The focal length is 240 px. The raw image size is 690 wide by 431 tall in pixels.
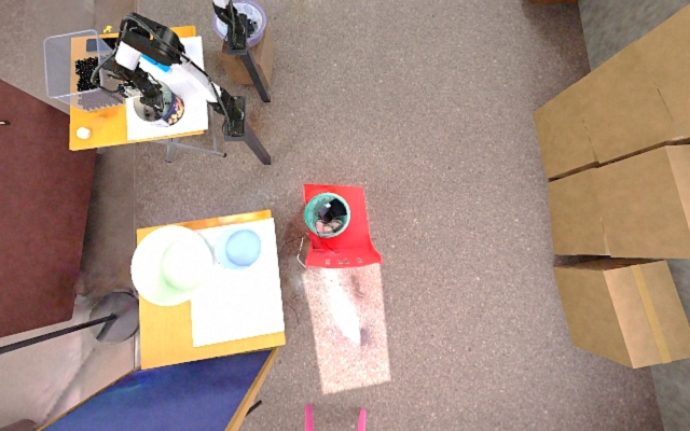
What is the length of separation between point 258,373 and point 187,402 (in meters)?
0.298

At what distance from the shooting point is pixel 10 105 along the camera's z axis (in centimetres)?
109.9

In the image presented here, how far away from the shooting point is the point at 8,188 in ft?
3.563

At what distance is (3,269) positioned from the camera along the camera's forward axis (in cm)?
106.6

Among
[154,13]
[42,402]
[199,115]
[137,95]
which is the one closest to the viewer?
[137,95]

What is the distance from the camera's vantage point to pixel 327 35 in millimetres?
1780

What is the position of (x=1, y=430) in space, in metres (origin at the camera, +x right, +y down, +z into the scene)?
(-1.839, 1.152, 1.279)

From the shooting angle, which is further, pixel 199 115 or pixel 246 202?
pixel 246 202

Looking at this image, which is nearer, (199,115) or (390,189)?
(199,115)

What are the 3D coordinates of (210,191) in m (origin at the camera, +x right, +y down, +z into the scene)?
(-0.906, -0.164, 1.613)

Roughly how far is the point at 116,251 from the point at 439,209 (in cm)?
213.8

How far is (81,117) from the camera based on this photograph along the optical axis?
112.6 cm

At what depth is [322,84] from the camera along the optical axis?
1731mm

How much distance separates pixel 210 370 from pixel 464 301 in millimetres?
1556

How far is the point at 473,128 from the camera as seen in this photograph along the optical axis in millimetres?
1722

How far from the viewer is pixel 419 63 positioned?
5.819ft

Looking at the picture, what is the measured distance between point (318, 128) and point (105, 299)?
172.4 centimetres
